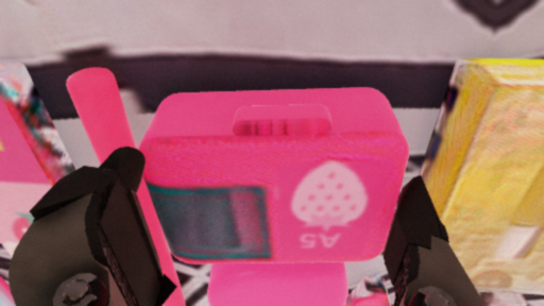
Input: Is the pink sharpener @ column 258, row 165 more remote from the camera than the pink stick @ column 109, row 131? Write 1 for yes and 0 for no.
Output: 0
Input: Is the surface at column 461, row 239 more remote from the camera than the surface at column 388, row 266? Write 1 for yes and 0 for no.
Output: 1
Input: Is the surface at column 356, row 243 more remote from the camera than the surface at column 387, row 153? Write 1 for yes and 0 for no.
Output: 1
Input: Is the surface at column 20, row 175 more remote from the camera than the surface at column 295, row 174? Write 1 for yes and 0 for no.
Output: 1
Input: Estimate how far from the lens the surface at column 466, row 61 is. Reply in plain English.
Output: I'd say 12.8 centimetres.
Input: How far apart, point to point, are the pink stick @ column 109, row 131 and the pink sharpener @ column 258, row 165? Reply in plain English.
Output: ~6.3 centimetres
